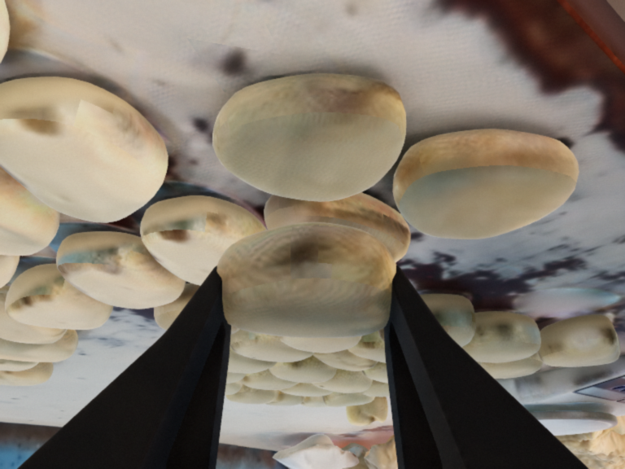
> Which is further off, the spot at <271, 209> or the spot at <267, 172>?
The spot at <271, 209>
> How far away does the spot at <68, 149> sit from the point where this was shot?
143 mm
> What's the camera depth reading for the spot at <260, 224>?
215 mm
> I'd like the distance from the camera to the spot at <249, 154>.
147 mm
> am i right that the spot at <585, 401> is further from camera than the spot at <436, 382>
Yep
